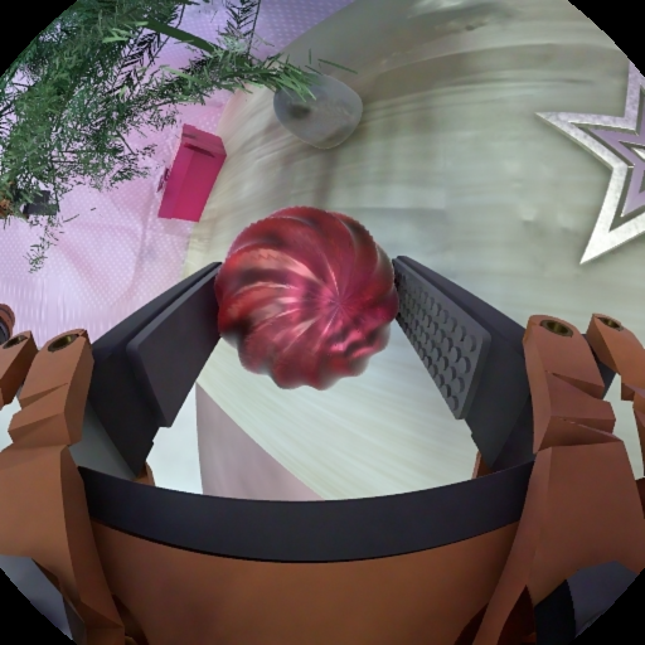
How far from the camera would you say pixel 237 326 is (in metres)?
0.072

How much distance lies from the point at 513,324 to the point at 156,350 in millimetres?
69

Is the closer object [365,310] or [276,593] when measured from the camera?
[276,593]

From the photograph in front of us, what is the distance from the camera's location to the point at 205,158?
42.3cm

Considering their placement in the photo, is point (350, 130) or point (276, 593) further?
point (350, 130)

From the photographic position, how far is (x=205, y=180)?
461 mm

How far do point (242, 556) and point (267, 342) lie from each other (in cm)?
5.6

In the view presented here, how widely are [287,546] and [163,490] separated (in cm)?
1.1

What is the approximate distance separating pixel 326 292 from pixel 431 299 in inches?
0.99

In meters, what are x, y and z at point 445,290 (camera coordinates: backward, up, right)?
(-0.062, 0.008, 0.030)

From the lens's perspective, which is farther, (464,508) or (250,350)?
(250,350)

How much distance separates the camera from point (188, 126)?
443 millimetres

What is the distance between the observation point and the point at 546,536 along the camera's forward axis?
9 millimetres

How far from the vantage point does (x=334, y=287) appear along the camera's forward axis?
6.5 centimetres

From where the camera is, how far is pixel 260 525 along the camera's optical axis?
0.053 ft

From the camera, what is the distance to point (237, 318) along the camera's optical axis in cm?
7.1

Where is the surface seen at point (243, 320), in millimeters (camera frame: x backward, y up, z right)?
(-69, 0, -20)
